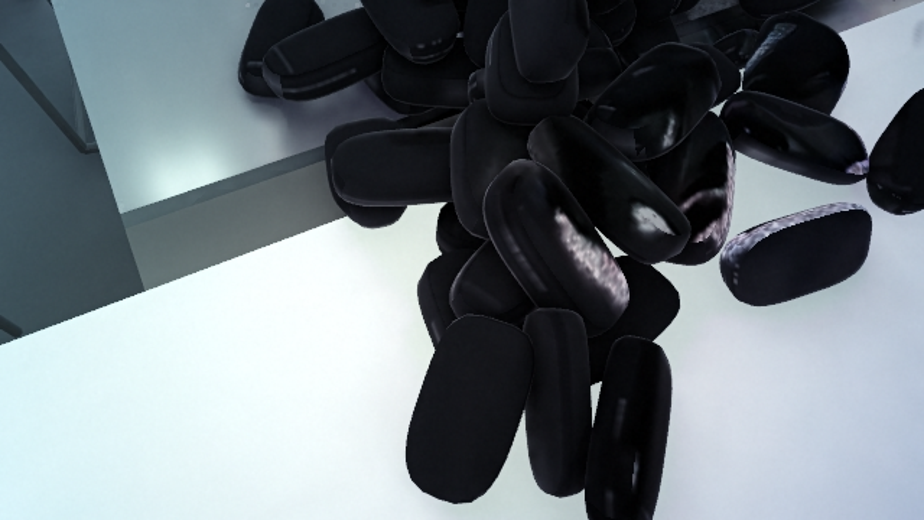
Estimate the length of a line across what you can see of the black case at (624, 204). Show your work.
True size ≈ 15.7 cm
Edges: (541, 121), (675, 255)
Size in the image = √((675 − 541)² + (255 − 121)²) = 190 px
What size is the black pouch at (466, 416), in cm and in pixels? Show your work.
True size ≈ 14.4 cm
Edges: (439, 499), (498, 320)
Size in the image = √((498 − 439)² + (499 − 320)²) = 188 px
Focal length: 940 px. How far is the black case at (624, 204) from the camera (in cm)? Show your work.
Distance = focal length × true size ÷ size in the image = 940 × 15.7 ÷ 190 = 77.7 cm
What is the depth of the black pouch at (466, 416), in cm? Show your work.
Distance = focal length × true size ÷ size in the image = 940 × 14.4 ÷ 188 = 72.0 cm
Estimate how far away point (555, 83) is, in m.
0.785
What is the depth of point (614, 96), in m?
0.817
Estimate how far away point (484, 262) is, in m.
0.775
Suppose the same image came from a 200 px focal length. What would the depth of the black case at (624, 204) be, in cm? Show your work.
Distance = focal length × true size ÷ size in the image = 200 × 15.7 ÷ 190 = 16.5 cm
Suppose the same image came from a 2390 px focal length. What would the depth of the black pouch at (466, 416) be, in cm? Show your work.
Distance = focal length × true size ÷ size in the image = 2390 × 14.4 ÷ 188 = 183.1 cm
